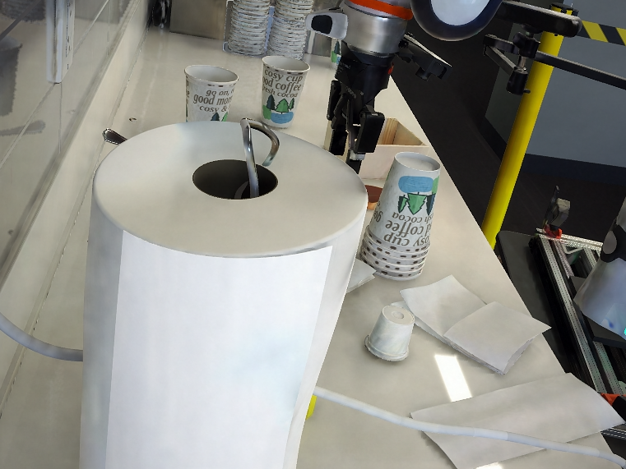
Q1. So is point column 573, row 321 further from the camera than 240 cm, would you say?
A1. no

Q2. Compute the depth of point column 541, row 39 in camera coordinates. Report lengths in centimetres.
A2. 232.0 cm

Q3. The white cable @ column 360, row 406 is how far from the camera (centimetres)?
A3. 61.6 cm

Q4. How much farther from the viewer is point column 168, row 120 than the cup @ column 382, row 259 (centimetres)?
A4. 35.7 cm

Q5. How distant is the white cable @ column 360, row 406 from the cup @ column 382, row 259 (centimetres)?
A5. 39.7 cm

Q6. how far away is point column 588, row 353 from the camera in this shot
Report lengths in centimetres.
A6. 103.9 cm

Q7. I need the actual distance from point column 51, row 267 to the white folded paper @ column 469, row 327, not the on-screen one. Report lengths in centimetres.
A7. 49.4 cm

